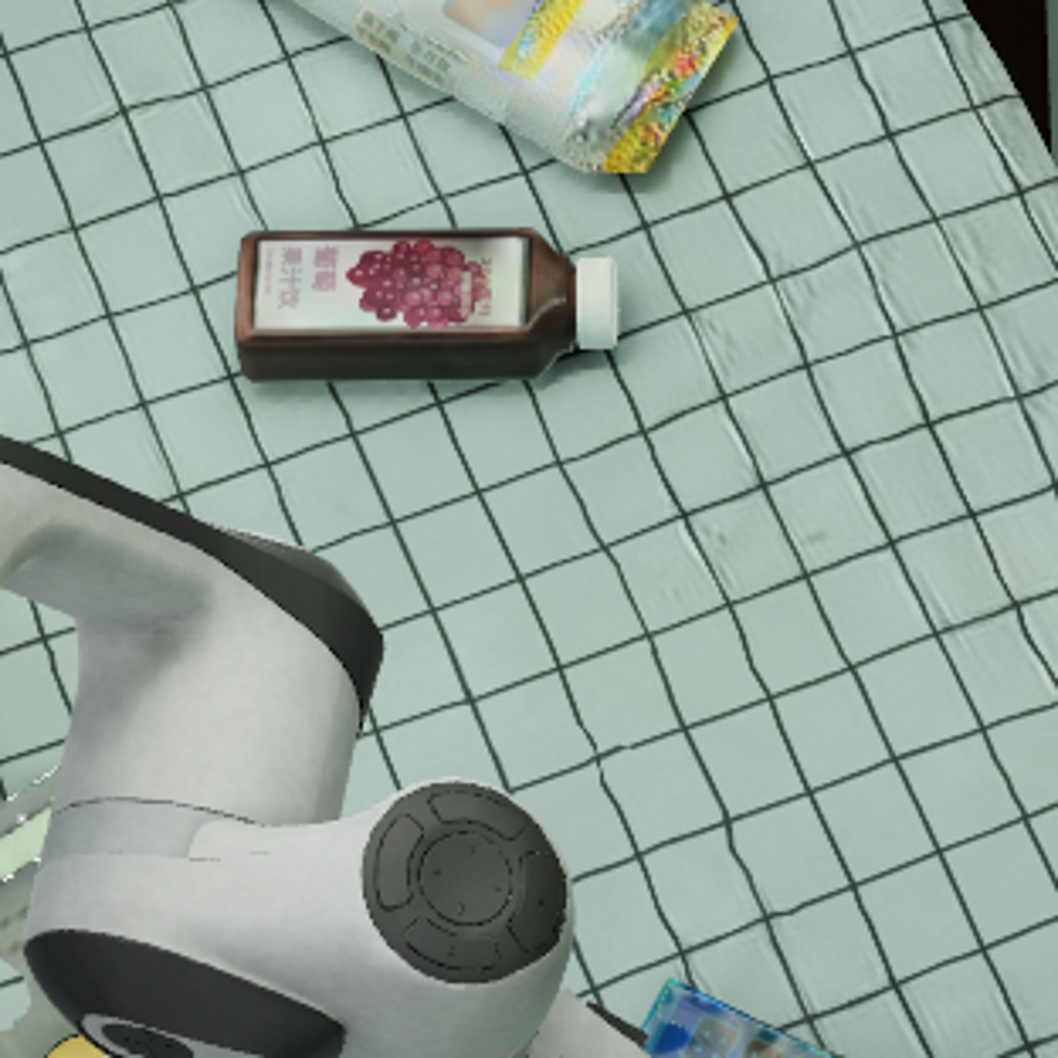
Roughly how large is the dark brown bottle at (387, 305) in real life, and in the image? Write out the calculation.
Real span ≈ 14.0 cm
Endpoints: (233, 305), (576, 305)
Span in the image = 576 - 233 = 343 px
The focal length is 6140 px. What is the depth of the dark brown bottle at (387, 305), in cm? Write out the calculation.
Depth = focal length × real span / span in the image = 6140 × 14.0 / 343 = 250.6 cm
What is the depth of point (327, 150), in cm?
258.4
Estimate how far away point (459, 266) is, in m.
2.515
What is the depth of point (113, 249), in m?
2.564
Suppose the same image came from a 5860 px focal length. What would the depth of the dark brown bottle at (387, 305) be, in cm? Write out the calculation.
Depth = focal length × real span / span in the image = 5860 × 14.0 / 343 = 239.2 cm
